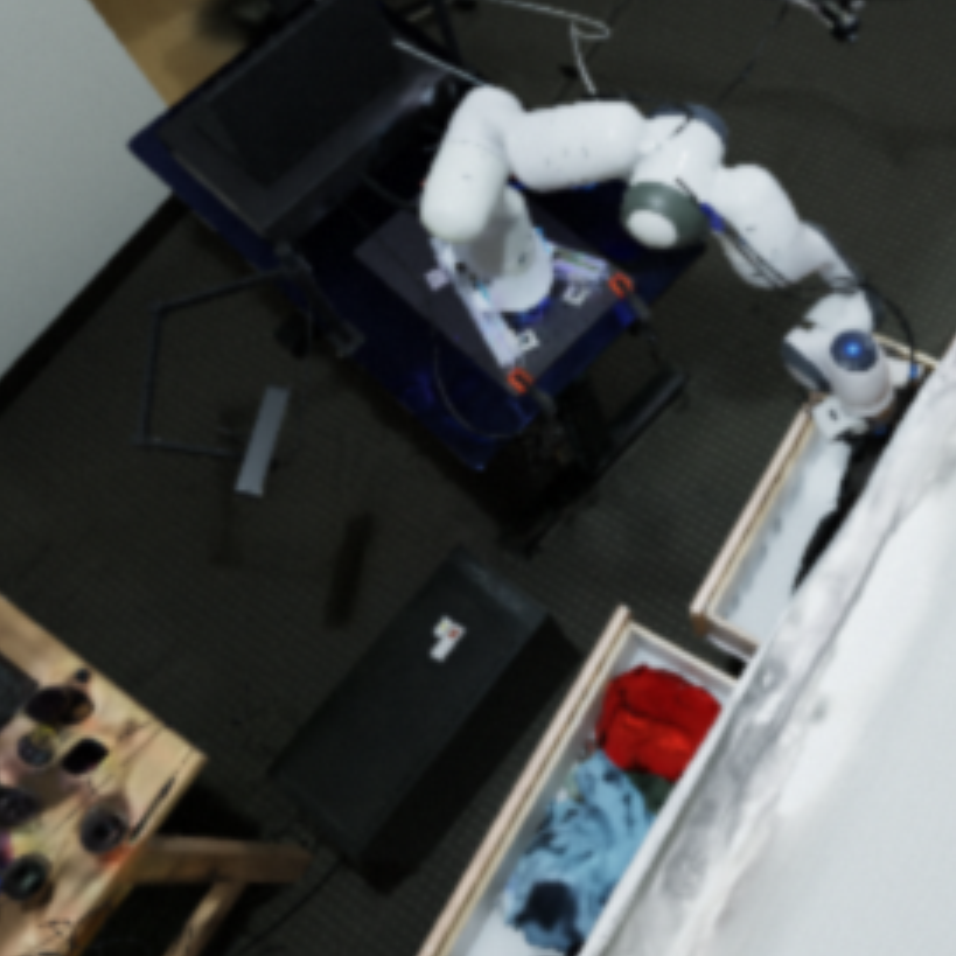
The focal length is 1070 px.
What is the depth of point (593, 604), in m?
2.46
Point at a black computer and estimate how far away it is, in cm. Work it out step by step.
Location: (386, 712)
Edges: (329, 834), (528, 595)
Size in pixels = √((528 − 329)² + (834 − 595)²) = 311 px
Actual size ≈ 53.5 cm
Distance from the camera = focal length × actual size ÷ size in pixels = 1070 × 53.5 ÷ 311 = 184.1 cm
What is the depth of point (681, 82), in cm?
307.4
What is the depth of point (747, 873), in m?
1.12
